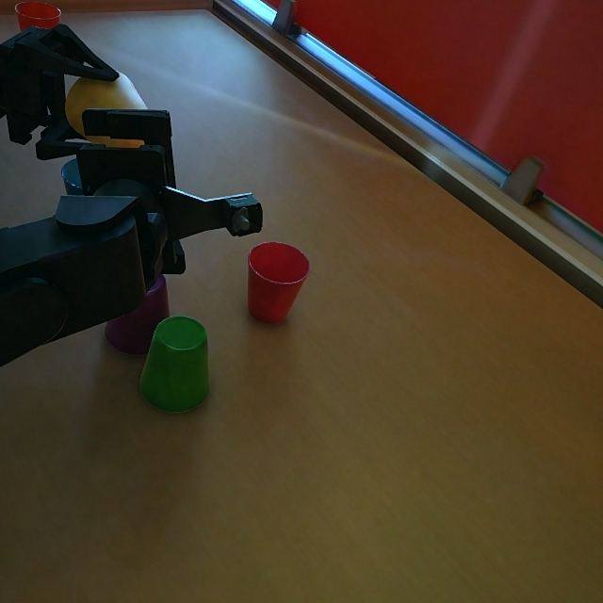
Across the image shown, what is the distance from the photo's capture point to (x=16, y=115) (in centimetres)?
60.7

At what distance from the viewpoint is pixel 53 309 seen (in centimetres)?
35.6

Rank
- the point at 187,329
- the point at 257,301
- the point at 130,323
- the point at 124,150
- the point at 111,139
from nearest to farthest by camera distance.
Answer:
the point at 124,150, the point at 111,139, the point at 187,329, the point at 130,323, the point at 257,301

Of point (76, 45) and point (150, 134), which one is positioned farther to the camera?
point (76, 45)

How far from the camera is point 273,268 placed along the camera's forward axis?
2.521 feet

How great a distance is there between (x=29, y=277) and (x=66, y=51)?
34.3 cm

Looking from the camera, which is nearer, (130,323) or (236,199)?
(236,199)

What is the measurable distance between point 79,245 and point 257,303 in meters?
0.378

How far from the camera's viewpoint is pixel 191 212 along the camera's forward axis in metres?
0.469

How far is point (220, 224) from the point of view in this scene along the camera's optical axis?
0.480 meters

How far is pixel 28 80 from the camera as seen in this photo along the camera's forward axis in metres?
0.571

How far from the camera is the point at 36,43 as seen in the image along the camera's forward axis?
55.2 centimetres

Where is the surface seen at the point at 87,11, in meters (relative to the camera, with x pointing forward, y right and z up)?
(1.332, -0.476, 0.643)

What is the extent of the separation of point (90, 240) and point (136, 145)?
232 mm

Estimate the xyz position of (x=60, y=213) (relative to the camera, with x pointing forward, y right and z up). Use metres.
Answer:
(0.384, -0.154, 0.056)

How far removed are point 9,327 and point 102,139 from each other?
281mm

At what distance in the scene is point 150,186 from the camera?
46.2cm

